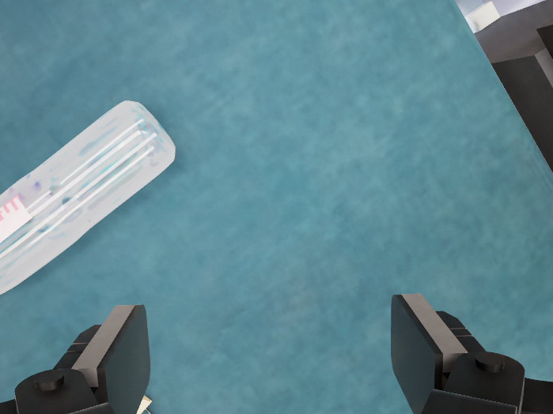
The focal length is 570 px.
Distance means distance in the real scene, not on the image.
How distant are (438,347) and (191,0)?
0.333 m

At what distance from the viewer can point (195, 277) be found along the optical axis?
42.0 cm

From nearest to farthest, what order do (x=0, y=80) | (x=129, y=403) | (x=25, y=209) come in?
1. (x=129, y=403)
2. (x=25, y=209)
3. (x=0, y=80)

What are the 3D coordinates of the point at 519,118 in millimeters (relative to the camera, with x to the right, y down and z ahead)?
(177, -64, 416)

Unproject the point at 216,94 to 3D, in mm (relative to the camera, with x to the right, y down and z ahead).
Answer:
(-42, -79, 399)

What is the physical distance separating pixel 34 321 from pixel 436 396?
393mm

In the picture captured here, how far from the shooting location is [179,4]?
0.388 m

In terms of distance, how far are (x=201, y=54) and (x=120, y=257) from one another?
156mm

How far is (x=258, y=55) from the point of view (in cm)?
39.7

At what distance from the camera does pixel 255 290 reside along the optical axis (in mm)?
425

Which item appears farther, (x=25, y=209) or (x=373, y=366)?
(x=373, y=366)

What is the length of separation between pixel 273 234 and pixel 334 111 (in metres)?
0.099

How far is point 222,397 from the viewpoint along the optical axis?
17.21 inches

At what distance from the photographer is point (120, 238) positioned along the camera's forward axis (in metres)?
0.412

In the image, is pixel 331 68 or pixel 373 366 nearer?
pixel 331 68

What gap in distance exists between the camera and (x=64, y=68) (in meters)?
0.390

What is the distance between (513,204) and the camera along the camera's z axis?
16.75 inches
